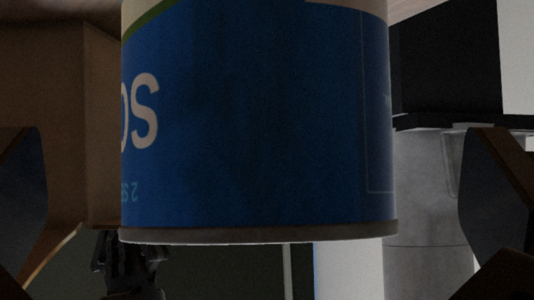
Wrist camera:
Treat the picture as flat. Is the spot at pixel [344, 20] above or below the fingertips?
above

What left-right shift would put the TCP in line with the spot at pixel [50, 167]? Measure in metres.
left by 0.106 metres

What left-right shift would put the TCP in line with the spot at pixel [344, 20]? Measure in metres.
right by 0.019 metres

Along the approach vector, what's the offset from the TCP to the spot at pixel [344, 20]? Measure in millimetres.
approximately 10 millimetres

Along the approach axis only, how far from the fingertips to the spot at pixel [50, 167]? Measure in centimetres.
approximately 19.1 centimetres

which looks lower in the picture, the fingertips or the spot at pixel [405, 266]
the spot at pixel [405, 266]

